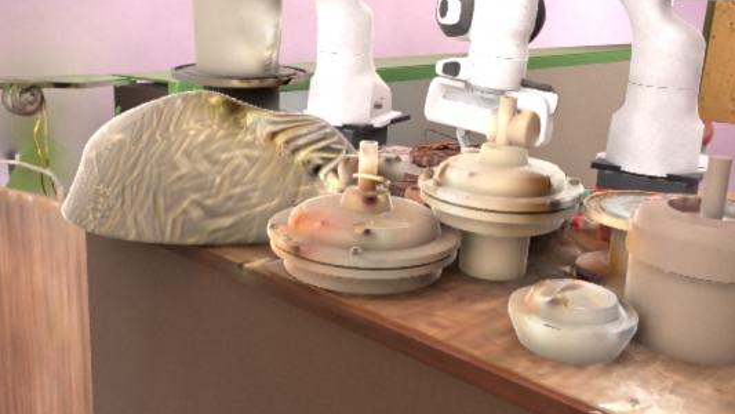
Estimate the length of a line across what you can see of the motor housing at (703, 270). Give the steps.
Real span ≈ 16.9 cm
Opposite edges: (685, 361), (726, 156)
Apparent span = √((726 - 685)² + (361 - 156)²) = 209 px
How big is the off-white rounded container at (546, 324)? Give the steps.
Real span ≈ 9.9 cm
Opposite edges: (508, 312), (635, 330)
Apparent span = √((635 - 508)² + (330 - 312)²) = 128 px
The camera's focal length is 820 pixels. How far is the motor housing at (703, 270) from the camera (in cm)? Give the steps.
Depth = focal length × real span / apparent span = 820 × 16.9 / 209 = 66.3 cm
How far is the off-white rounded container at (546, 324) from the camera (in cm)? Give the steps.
Depth = focal length × real span / apparent span = 820 × 9.9 / 128 = 63.4 cm
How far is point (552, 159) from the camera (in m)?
2.798
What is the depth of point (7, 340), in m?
1.250
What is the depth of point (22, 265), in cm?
119.2
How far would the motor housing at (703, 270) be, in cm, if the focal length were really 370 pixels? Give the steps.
Depth = focal length × real span / apparent span = 370 × 16.9 / 209 = 29.9 cm
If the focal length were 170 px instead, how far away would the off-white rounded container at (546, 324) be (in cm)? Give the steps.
Depth = focal length × real span / apparent span = 170 × 9.9 / 128 = 13.1 cm
